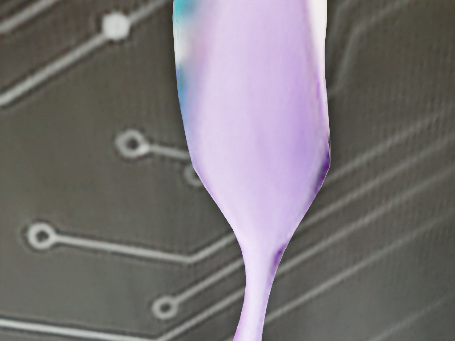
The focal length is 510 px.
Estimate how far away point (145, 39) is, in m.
0.065
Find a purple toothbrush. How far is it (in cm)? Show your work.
Location: (282, 129)
Edge pixels: (195, 171), (329, 167)
Size in the image = √((329 - 195)² + (171 - 167)²) = 134 px
Physical size ≈ 1.4 cm
Depth = focal length · physical size / size in the image = 510 · 1.4 / 134 = 5.3 cm
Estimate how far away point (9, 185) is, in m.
0.068
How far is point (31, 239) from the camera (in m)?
0.070
